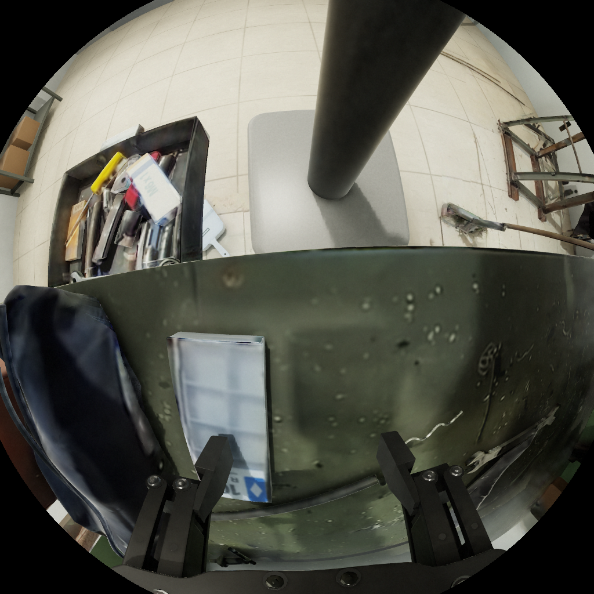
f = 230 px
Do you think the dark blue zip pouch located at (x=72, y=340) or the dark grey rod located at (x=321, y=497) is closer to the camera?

the dark blue zip pouch

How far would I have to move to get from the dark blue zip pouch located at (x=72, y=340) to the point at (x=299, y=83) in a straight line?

approx. 51.2 inches

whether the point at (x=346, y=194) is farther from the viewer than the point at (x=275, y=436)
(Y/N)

Y

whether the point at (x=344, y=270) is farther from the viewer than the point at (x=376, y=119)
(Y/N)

N

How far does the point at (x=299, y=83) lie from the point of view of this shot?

approx. 30.5 inches

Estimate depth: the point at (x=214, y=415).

approx. 3.2 inches

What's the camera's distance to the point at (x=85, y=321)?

approx. 2.7 inches

